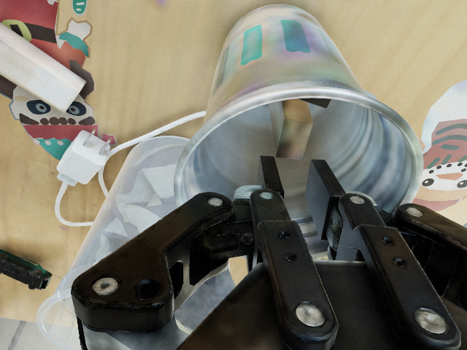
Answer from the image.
Input: What advance is still needed to bring the fingertips level with the white cable located at (171, 126) (inches)?
Output: 3.6 inches
Input: How far does the arm still need to advance before the fingertips are even with the rectangular wooden block located at (17, 54) (inches)?
Output: 2.7 inches
Input: You're trying to reach the white cable located at (171, 126). Move left or right?
Output: left
Input: Should the arm shift up or down, in the image from its camera, to be aimed at the rectangular wooden block located at (17, 54)?
Output: up
Input: The spot at (57, 231) - up or down from the tool axis in the wrist image?
Output: down
Input: Determine the displacement, expressed in the gripper frame, that brings the fingertips to the spot at (65, 229). Use inches.
Output: 7.9 inches left, 5.2 inches down, 5.6 inches forward
Input: Along the gripper's pointing direction, how far is the fingertip plane from the white charger (inches)?
Output: 3.4 inches
